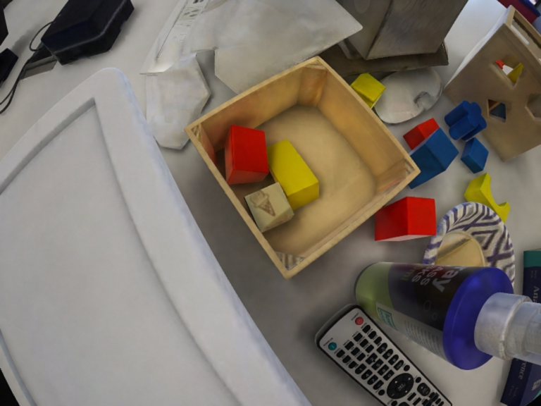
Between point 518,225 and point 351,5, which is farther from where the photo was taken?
point 518,225

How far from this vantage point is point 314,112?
240 millimetres

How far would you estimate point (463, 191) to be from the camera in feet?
0.752

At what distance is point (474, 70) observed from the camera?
7.63 inches

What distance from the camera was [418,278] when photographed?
117 mm

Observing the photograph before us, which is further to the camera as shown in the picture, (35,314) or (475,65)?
(475,65)

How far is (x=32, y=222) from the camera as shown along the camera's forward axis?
0.100 m

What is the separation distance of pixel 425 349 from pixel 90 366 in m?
0.290

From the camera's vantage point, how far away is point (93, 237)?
100mm

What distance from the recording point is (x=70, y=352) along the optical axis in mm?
86

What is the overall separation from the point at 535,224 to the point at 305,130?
15.34 inches

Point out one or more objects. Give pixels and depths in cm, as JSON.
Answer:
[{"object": "small wooden box", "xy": [345, 128], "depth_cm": 22.1}, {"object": "spray bottle", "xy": [485, 297], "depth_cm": 7.2}, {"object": "remote control", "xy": [353, 354], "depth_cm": 17.4}, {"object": "blue block", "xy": [478, 155], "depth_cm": 21.8}]

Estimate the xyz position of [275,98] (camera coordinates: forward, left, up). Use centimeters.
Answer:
(20.8, -0.5, 9.4)

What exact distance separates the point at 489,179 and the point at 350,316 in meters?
0.218

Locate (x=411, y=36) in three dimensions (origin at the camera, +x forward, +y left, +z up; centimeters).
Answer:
(17.3, -13.7, 16.1)

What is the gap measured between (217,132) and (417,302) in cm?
18.9

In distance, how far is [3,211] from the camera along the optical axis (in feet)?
0.328

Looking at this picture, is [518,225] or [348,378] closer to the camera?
[348,378]
